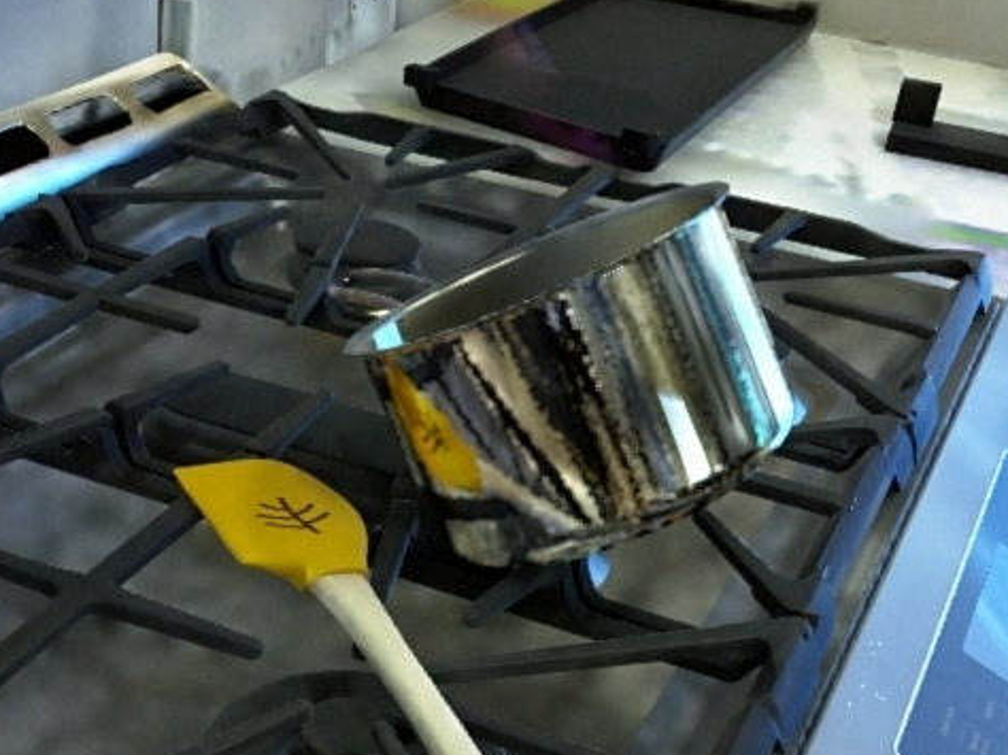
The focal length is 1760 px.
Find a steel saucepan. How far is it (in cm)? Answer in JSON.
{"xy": [539, 403], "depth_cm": 65.7}
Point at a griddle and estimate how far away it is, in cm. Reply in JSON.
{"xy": [598, 77], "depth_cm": 147.2}
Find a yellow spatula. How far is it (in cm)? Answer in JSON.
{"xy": [300, 511], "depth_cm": 72.2}
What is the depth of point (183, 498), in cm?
73.3
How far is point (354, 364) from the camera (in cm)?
104.7
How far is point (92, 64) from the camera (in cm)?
119.2
